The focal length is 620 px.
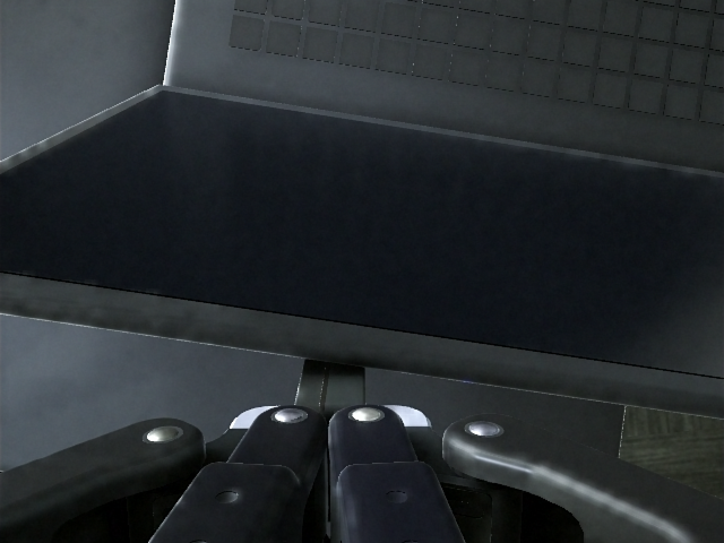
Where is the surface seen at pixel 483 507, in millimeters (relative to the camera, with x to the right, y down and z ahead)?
(17, 34, 89)

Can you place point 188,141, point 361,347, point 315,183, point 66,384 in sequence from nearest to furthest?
point 361,347, point 315,183, point 188,141, point 66,384

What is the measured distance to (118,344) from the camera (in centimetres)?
33.1

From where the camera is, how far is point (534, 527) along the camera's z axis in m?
0.097

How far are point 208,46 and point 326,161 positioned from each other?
0.428ft

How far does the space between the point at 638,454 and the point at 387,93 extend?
1.248 m

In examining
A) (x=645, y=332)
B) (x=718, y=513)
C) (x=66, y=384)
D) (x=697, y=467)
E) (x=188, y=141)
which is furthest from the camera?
(x=697, y=467)

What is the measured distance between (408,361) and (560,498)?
0.149ft

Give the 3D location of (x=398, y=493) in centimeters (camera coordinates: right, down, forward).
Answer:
(0.4, 2.5, 7.0)

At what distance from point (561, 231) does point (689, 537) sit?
139mm

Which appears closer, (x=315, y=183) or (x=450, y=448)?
(x=450, y=448)

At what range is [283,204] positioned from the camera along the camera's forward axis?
0.183 metres

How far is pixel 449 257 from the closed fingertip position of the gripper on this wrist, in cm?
4.7

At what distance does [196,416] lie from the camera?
1.088 ft

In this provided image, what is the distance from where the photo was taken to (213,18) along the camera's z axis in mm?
315

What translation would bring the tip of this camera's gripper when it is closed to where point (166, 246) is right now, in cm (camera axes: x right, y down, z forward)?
(-4.0, -3.4, 0.1)

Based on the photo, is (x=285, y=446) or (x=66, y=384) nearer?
(x=285, y=446)

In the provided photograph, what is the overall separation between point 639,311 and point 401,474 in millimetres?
102

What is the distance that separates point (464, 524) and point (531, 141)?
10.29 inches

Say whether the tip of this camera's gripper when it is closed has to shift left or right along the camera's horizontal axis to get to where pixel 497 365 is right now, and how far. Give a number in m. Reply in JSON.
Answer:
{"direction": "right", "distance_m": 0.032}

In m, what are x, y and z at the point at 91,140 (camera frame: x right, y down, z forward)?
(-0.091, -0.044, 0.209)

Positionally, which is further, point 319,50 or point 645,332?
point 319,50

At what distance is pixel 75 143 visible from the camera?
0.205 metres

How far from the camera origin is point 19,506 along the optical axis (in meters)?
0.075

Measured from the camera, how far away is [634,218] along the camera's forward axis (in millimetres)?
220

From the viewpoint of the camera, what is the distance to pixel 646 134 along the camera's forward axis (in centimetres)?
32.1

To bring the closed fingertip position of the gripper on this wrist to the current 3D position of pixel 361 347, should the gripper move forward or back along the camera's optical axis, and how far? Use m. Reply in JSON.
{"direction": "back", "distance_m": 0.025}
